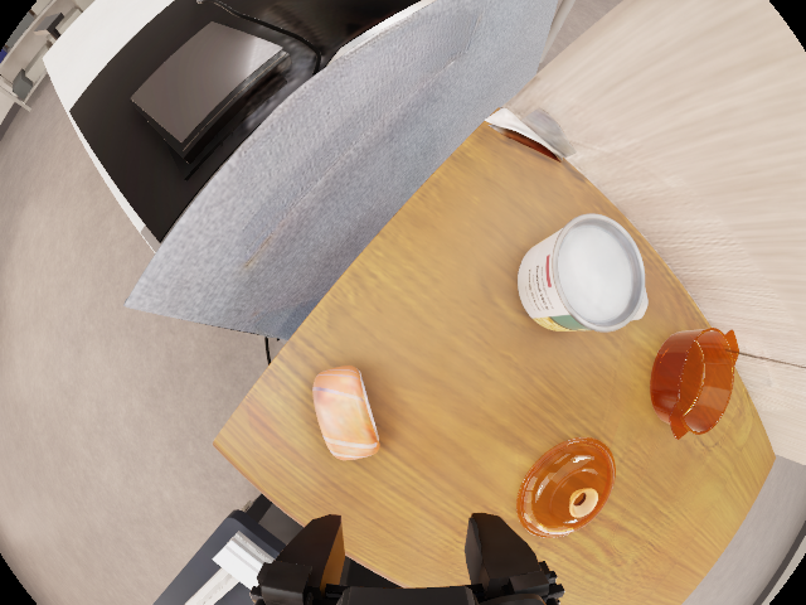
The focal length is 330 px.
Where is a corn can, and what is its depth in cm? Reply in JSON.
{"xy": [549, 304], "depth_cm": 17.1}
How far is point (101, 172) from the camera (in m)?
0.201
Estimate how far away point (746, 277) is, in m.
0.146
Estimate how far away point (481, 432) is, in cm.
20.3
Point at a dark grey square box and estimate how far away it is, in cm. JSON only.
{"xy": [185, 85], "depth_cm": 18.9}
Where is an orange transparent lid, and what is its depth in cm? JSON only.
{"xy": [563, 472], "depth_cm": 18.5}
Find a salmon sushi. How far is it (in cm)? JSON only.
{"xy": [333, 405], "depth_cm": 17.1}
